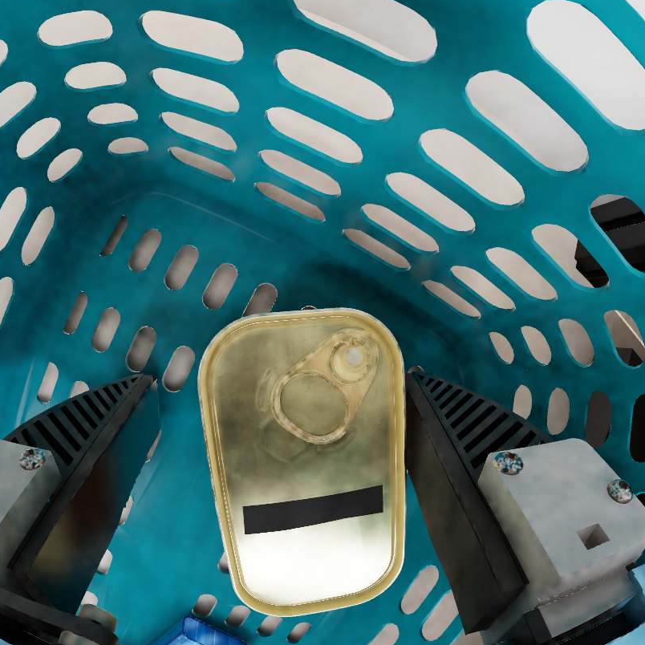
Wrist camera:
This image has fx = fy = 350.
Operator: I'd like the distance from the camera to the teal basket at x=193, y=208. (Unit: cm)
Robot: roughly 13.3 centimeters
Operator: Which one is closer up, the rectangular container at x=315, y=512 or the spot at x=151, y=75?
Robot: the spot at x=151, y=75
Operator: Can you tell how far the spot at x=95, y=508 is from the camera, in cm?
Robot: roughly 6.6 centimeters
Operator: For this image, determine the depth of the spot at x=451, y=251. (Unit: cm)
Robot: roughly 9.7 centimeters
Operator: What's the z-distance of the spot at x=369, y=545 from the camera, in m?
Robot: roughly 0.096 meters
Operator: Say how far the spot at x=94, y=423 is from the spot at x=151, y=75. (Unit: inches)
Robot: roughly 3.9 inches
